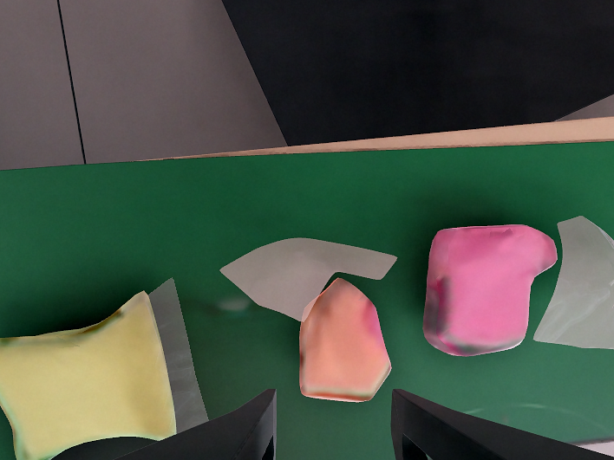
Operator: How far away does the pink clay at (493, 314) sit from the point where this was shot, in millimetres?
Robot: 161
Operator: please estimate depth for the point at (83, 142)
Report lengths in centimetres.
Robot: 90.2
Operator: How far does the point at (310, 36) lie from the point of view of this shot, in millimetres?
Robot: 640
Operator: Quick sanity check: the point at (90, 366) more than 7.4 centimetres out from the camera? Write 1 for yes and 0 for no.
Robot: 1
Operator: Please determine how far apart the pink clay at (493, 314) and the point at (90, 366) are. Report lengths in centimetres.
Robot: 14.1
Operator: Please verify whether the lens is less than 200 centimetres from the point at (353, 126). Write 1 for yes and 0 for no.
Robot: 1
